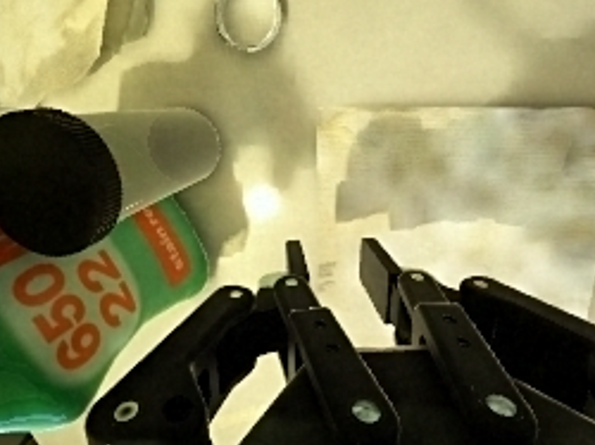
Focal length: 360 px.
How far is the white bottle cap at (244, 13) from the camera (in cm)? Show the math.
Actual span ≈ 3.5 cm
Edge pixels: (214, 13), (280, 13)
Span in the image = 280 - 214 = 66 px
Depth = focal length × actual span / span in the image = 360 × 3.5 / 66 = 19.1 cm
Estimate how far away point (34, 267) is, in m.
0.138
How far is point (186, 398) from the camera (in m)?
0.075
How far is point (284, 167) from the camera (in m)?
0.209
